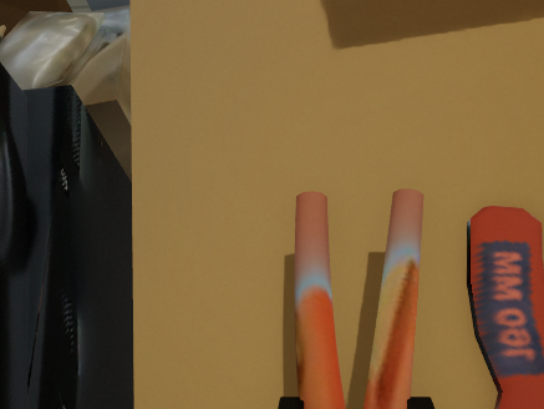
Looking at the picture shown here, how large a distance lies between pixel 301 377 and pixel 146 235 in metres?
0.110

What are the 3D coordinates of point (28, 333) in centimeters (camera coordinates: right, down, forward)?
(-9.9, 5.3, 24.7)

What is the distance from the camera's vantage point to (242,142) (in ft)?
0.917

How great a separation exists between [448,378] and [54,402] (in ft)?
0.551

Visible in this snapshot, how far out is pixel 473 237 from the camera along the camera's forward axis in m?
0.244

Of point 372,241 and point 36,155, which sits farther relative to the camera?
point 36,155

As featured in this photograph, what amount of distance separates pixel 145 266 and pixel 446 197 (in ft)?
0.450

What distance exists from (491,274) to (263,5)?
0.618 ft

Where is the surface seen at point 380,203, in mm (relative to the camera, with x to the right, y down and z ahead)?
(50, 0, 259)

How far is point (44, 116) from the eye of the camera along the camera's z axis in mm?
296

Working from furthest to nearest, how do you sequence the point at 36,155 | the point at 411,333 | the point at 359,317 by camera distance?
1. the point at 36,155
2. the point at 359,317
3. the point at 411,333

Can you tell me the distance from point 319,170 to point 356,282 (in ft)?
0.188

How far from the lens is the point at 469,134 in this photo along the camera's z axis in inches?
10.70

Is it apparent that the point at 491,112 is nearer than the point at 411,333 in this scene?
No

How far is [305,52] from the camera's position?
301 mm

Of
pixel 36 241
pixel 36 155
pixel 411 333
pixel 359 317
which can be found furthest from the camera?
pixel 36 155

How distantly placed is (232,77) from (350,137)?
6.9 centimetres

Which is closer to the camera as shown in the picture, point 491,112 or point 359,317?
point 359,317

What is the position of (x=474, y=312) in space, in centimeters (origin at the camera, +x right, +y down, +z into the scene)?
(8.4, 4.4, 23.0)

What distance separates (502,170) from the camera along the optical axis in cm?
26.2

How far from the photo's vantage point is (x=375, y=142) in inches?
10.78

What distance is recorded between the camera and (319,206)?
208mm

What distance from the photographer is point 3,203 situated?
0.251 m
